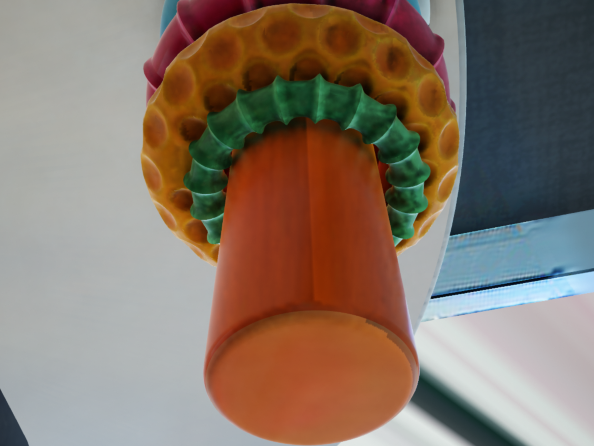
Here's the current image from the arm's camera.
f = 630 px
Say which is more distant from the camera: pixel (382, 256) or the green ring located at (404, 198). green ring located at (404, 198)
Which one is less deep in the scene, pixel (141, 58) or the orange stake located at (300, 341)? orange stake located at (300, 341)
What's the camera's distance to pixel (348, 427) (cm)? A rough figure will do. 12
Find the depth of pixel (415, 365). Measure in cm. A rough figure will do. 11
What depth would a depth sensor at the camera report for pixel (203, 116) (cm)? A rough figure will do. 16
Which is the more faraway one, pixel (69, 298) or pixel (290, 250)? pixel (69, 298)
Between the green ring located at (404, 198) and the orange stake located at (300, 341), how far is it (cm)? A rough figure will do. 7
